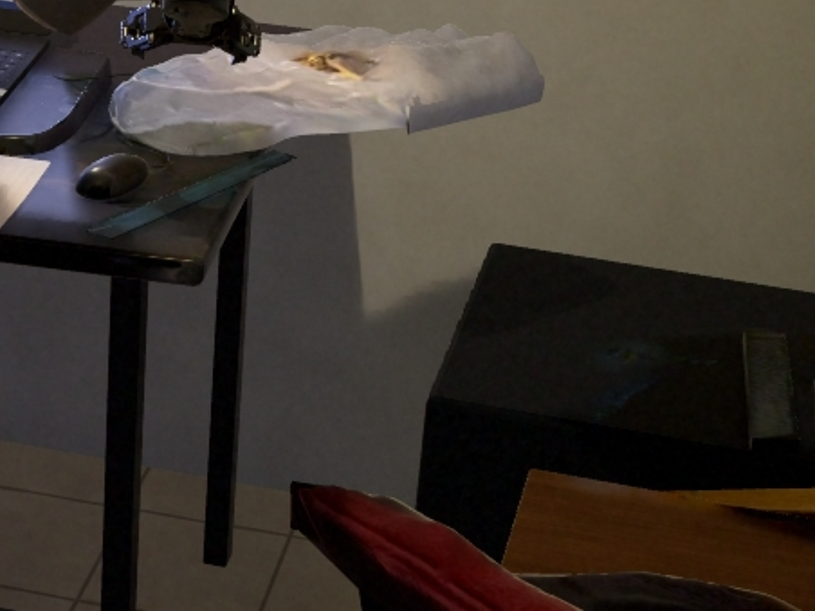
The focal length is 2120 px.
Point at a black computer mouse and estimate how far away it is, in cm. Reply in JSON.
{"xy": [112, 184], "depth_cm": 222.2}
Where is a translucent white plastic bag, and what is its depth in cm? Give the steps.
Position in the image: (375, 96)
Endpoints: (108, 108), (535, 61)
Size in pixels = √((535 - 108)² + (108 - 61)²) = 430 px
Actual size ≈ 50.1 cm
Depth = focal length · actual size / size in pixels = 2120 · 50.1 / 430 = 247.0 cm
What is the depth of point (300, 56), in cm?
242.1
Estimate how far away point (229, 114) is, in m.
2.346
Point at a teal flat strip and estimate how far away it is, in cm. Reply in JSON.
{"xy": [132, 220], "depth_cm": 217.2}
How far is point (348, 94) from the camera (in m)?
2.364
